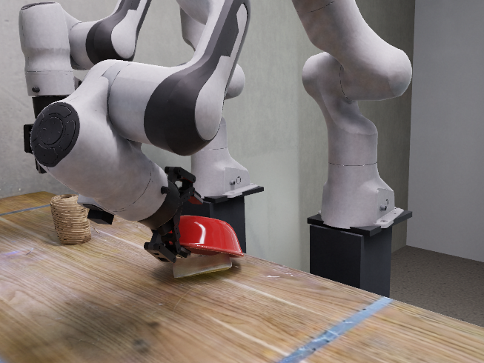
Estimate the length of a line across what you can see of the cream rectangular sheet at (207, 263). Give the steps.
Physical size ≈ 10.2 cm
Opposite edges: (172, 268), (231, 261)
Size in pixels = sqrt((231 - 172)^2 + (268 - 261)^2) = 59 px
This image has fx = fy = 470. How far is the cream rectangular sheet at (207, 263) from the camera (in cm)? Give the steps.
Depth = focal length * physical size / size in pixels = 470 * 10.2 / 59 = 81.3 cm
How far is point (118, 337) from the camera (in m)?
0.62
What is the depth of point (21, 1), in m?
1.43
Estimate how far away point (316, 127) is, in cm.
257.8
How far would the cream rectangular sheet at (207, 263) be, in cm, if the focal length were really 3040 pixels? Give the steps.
Depth = focal length * physical size / size in pixels = 3040 * 10.2 / 59 = 525.6 cm
